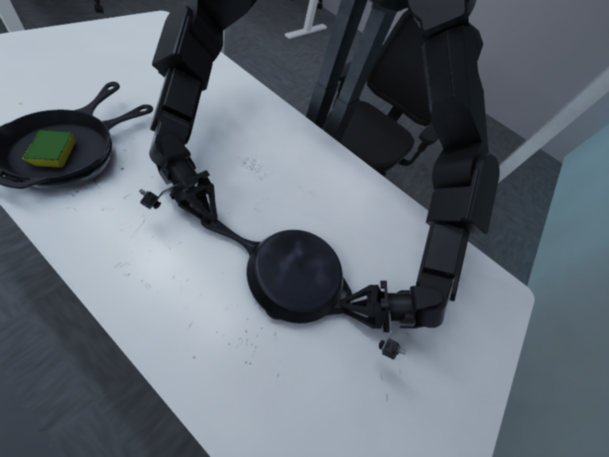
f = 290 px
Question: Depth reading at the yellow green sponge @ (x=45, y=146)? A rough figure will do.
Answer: around 63 centimetres

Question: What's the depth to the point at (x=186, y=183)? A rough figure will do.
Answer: around 59 centimetres

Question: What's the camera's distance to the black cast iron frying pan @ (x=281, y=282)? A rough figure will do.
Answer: around 58 centimetres

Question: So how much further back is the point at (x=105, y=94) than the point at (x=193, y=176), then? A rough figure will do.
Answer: around 14 centimetres

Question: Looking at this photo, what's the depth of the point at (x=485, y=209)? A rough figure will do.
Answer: around 59 centimetres

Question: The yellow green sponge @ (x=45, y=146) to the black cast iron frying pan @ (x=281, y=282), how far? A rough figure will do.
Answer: around 60 centimetres

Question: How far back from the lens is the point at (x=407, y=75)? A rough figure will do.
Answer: around 161 centimetres

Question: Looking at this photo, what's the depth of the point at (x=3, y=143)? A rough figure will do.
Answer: around 62 centimetres

